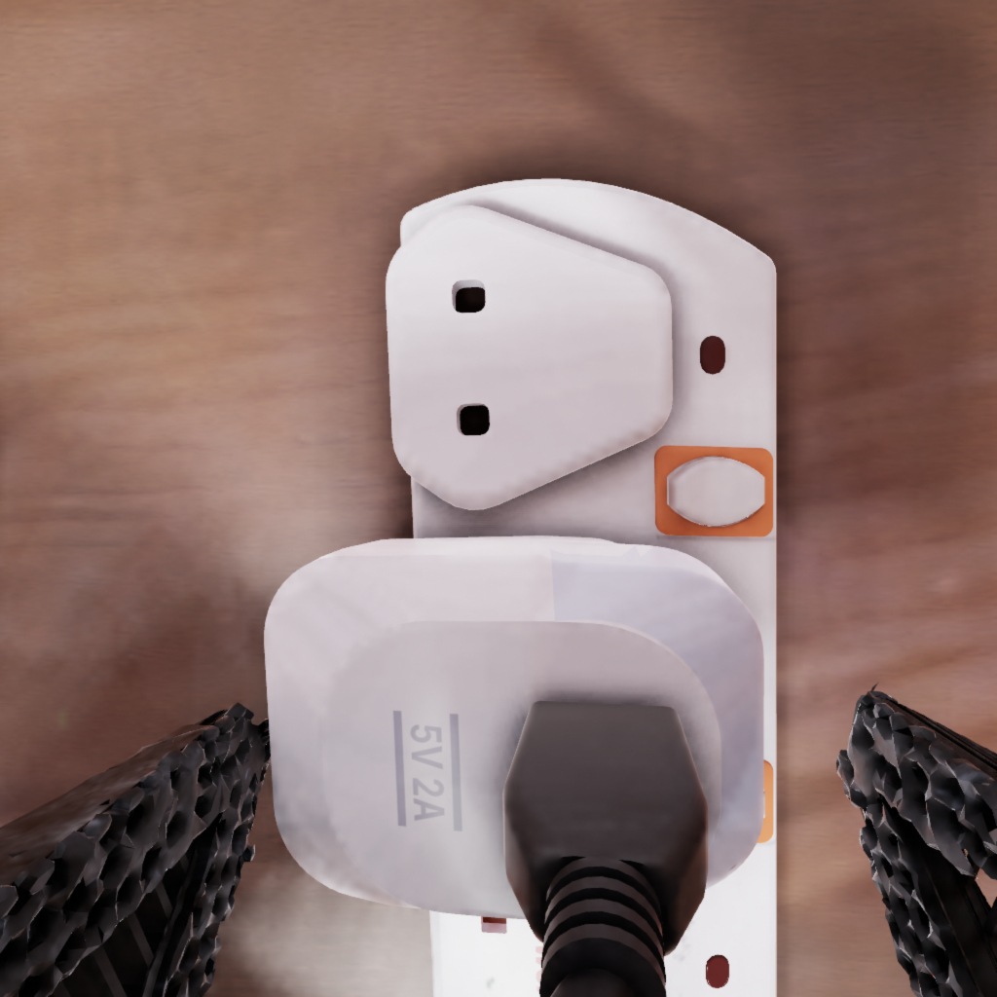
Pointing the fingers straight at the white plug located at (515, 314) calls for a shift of 5 mm left and 59 mm up.
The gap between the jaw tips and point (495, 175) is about 106 mm.
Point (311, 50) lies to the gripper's left.
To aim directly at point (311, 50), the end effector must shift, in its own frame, up.
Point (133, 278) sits 124 mm from the gripper's fingertips.
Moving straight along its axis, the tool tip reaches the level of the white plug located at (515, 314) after 26 mm.
